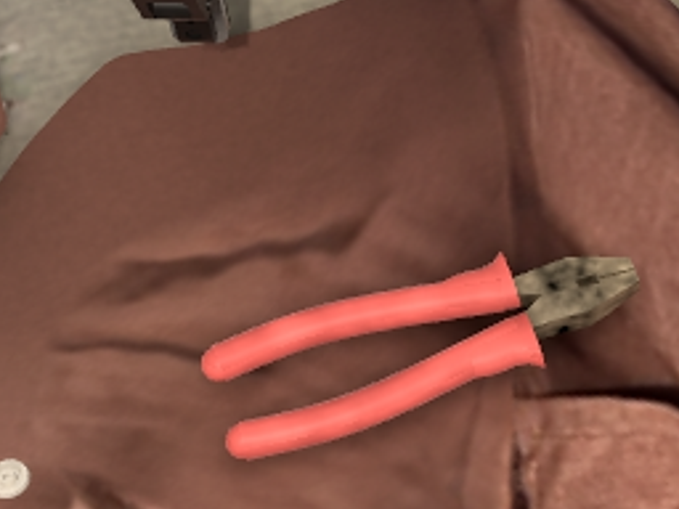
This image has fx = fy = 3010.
In camera coordinates, the red handled pliers near (486, 290) has a depth of 1.121 m.
The spot at pixel (356, 125) is at a depth of 1.201 m.
The z-distance from the camera to the spot at pixel (152, 422) is 1.129 m.
The spot at pixel (102, 414) has a depth from the camera of 1.136 m.
The camera is separated from the spot at pixel (420, 470) by 1.097 m.
The spot at pixel (348, 436) sits 1.108 m from the camera.
